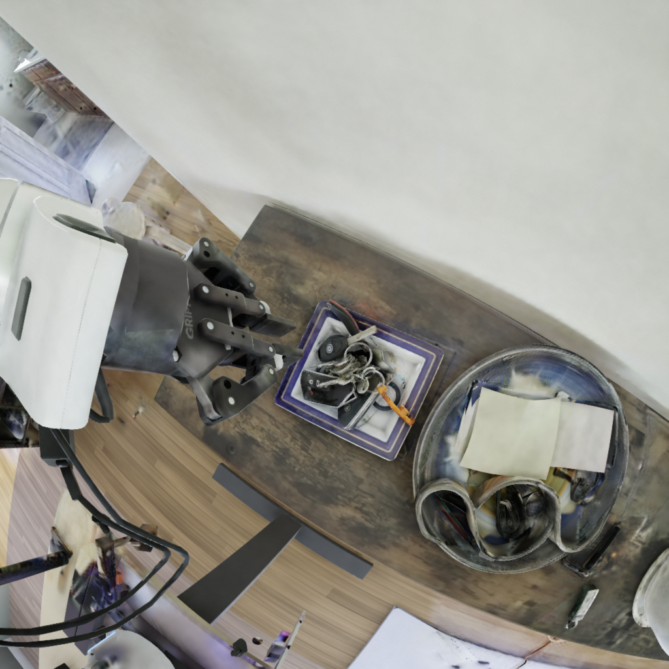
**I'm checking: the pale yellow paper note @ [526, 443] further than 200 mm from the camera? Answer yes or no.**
Yes

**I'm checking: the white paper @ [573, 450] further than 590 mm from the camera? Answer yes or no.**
No

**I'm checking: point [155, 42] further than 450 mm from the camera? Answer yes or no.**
No

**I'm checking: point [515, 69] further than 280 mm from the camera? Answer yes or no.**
No

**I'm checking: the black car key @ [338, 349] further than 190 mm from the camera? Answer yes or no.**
Yes

